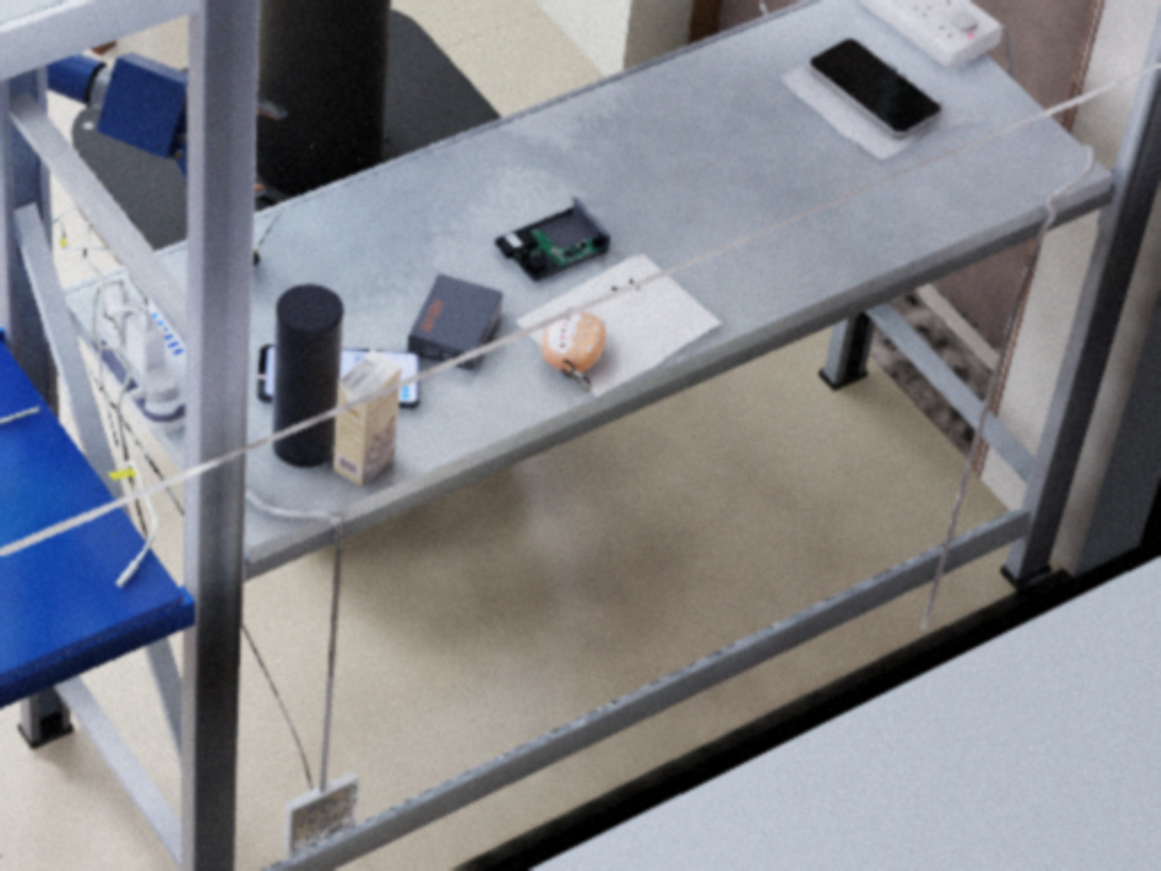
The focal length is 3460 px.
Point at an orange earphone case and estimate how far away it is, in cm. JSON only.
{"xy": [574, 348], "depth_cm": 351.8}
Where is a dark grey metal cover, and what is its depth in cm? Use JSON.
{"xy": [445, 314], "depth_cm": 354.4}
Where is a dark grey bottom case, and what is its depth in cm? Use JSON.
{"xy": [565, 225], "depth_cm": 368.2}
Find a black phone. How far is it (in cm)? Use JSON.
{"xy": [871, 87], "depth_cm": 385.3}
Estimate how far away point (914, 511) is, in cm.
440.7
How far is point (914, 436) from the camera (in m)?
4.494
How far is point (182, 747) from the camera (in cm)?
353.6
